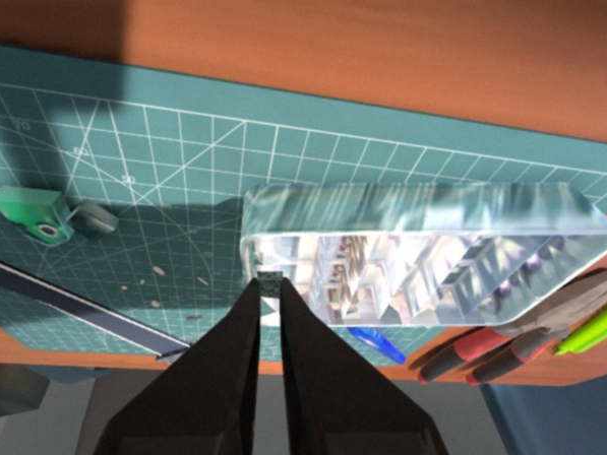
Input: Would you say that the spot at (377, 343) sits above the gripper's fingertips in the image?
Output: no
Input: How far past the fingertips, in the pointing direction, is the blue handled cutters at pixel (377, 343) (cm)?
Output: 3.3cm
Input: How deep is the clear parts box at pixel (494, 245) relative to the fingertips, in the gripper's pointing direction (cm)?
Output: 1.2cm
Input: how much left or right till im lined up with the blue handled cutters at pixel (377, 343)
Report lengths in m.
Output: right 0.070m
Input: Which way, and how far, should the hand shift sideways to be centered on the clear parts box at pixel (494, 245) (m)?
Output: right 0.095m
